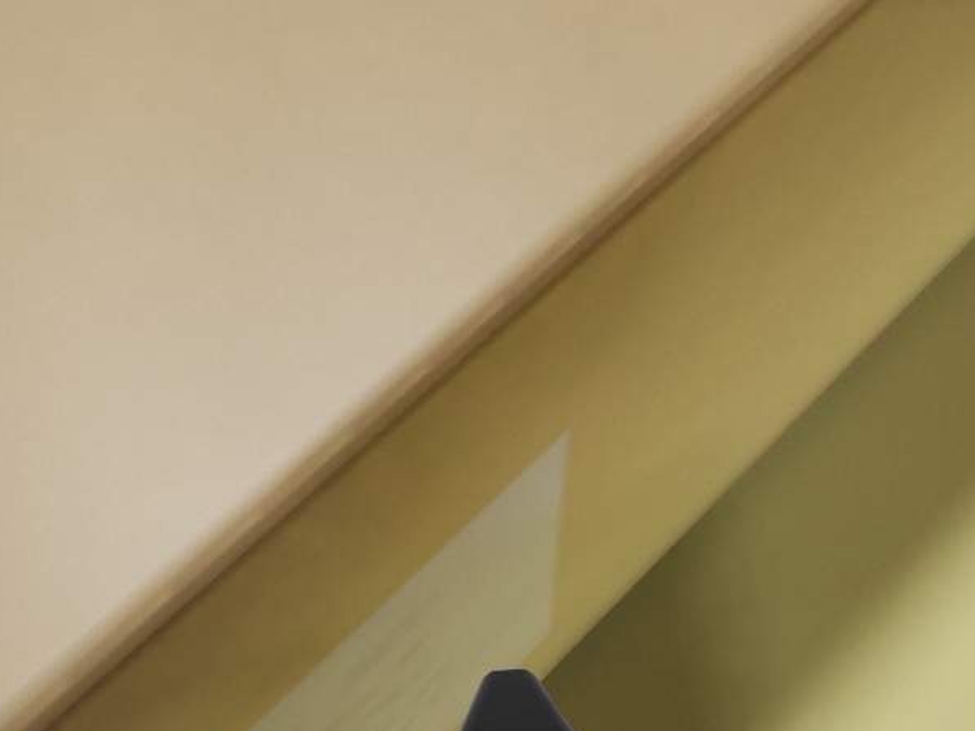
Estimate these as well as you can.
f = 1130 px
I'm the arm. In my wrist camera, how far is the spot at x=343, y=77 above or below where I'm pointing, in mm? Digits only. Positive means down.
Answer:
-59
how far left or right do the fingers have to go to be in line with the spot at x=732, y=418
Use mm. Digits only. Positive means left.
Answer:
-41
how much to nudge the hand left or right for the spot at x=343, y=77
Use mm. Digits only. Positive means left.
Answer:
15
What's the depth of the spot at x=732, y=418 in this frame, in mm? Digits only.
Answer:
186
In gripper-forward terms, how far away is the spot at x=343, y=77 from the tips, in mm? Digits only.
Answer:
16
